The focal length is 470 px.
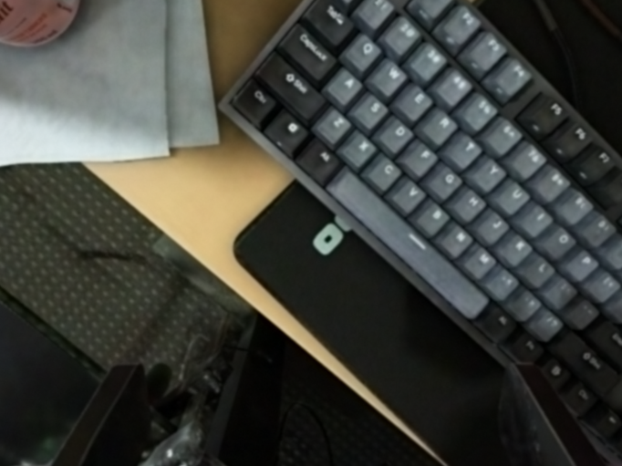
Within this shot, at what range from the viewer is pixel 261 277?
29.9cm

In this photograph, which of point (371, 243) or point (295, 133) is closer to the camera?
point (295, 133)

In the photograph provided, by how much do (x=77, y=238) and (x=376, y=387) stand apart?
0.960m

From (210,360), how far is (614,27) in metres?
0.386

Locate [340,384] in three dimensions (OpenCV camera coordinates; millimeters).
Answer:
(67, 339, 1053)

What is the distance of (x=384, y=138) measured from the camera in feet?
0.846

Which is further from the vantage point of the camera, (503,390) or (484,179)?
(484,179)

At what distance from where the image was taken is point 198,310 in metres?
1.109

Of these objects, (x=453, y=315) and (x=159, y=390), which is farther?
(x=159, y=390)

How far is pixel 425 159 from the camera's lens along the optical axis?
26.0cm

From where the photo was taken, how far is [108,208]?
1.067 m

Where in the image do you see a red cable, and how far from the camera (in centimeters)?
[590,7], 27.2 centimeters

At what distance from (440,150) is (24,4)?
22.7cm

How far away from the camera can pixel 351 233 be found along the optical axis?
0.295m

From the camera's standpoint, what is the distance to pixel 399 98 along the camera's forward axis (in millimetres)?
257

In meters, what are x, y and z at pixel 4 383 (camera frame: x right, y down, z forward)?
(-0.221, 0.108, 0.340)

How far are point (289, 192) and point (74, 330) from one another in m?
1.015

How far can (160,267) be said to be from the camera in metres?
1.091
